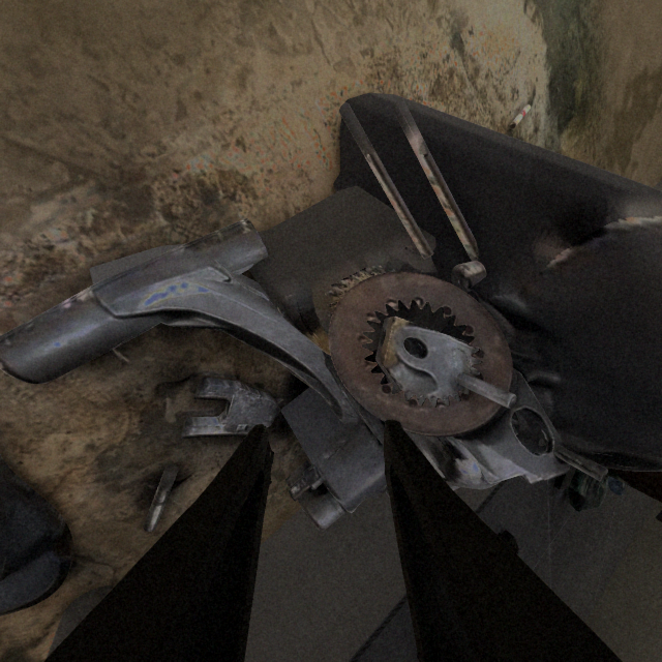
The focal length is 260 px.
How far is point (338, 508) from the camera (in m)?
0.274
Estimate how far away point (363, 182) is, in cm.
25.9
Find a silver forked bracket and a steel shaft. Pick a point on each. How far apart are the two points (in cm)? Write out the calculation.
Silver forked bracket: pixel (245, 397), depth ≈ 30.0 cm
Steel shaft: pixel (152, 523), depth ≈ 28.7 cm
Gap in the image plane ≈ 16.7 cm
Depth gap = 30.0 - 28.7 = 1.3 cm
Distance = √(gap in the image plane² + depth gap²) = √(16.7² + 1.3²) = 16.8 cm
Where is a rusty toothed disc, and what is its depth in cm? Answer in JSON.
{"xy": [343, 340], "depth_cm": 15.3}
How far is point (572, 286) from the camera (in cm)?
12.3
